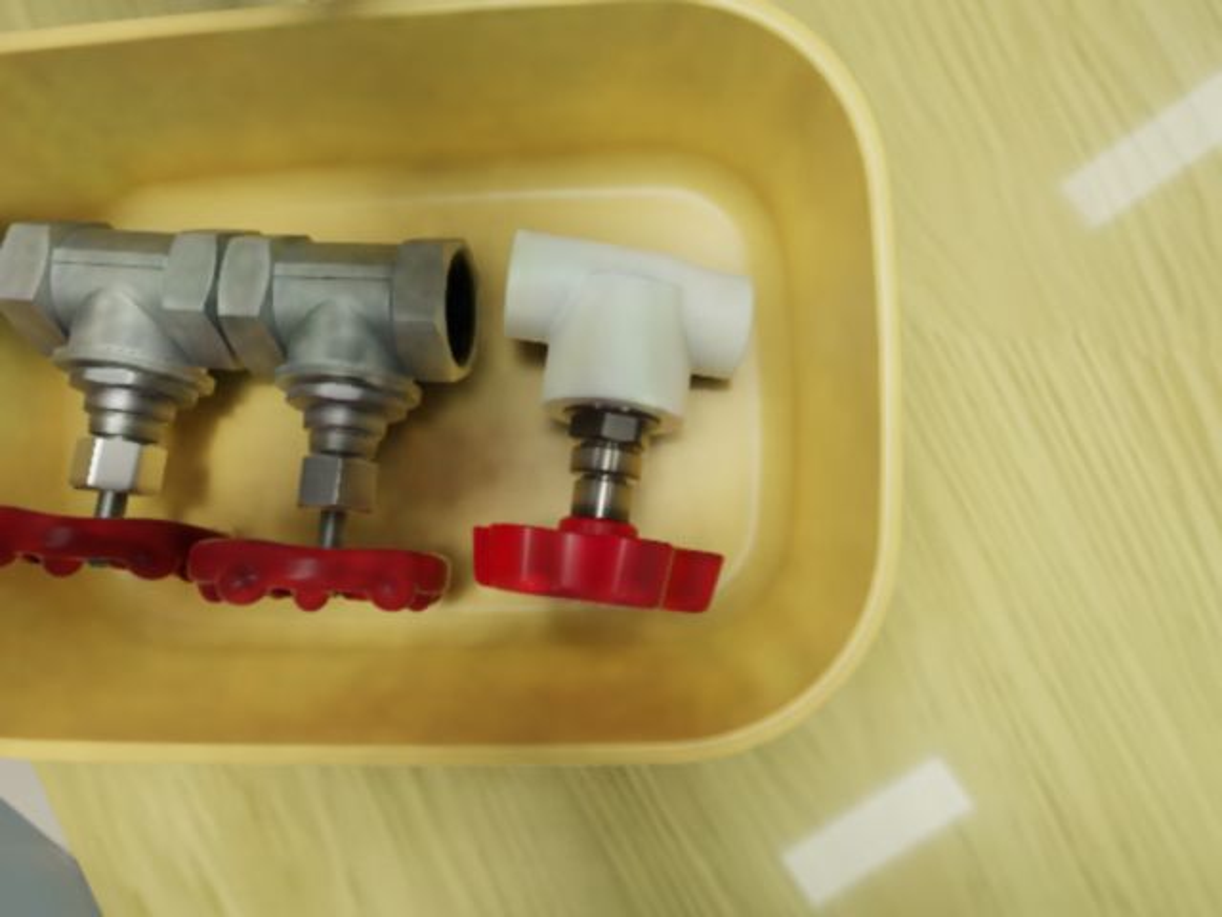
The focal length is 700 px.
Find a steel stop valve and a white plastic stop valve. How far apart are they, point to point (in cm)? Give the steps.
Steel stop valve: at (138, 358), depth ≈ 18.2 cm
White plastic stop valve: at (613, 360), depth ≈ 16.9 cm
Offset in the image plane ≈ 12.3 cm
Depth offset = 18.2 − 16.9 = 1.3 cm
Total distance = √(offset in the image plane² + depth offset²) = √(12.3² + 1.3²) = 12.4 cm
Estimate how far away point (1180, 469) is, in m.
0.200
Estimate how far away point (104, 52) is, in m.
0.159
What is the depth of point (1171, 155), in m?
0.201
